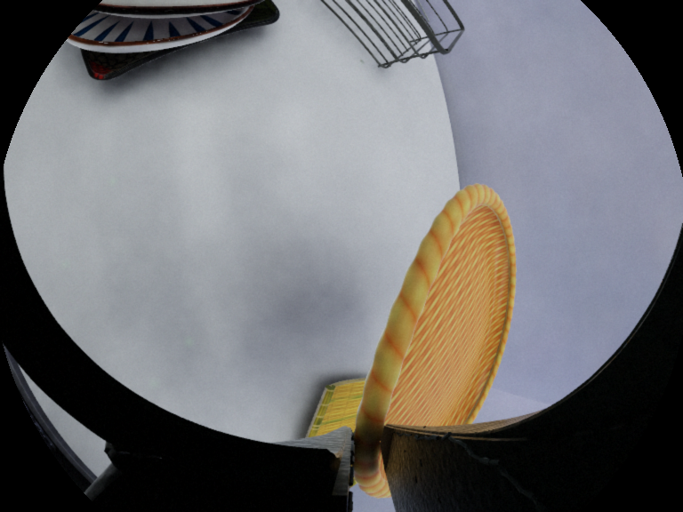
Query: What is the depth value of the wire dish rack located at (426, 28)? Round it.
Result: Roughly 0.18 metres
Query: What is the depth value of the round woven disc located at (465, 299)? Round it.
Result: Roughly 0.12 metres
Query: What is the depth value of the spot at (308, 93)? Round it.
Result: Roughly 0.22 metres
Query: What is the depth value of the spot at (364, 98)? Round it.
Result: Roughly 0.27 metres
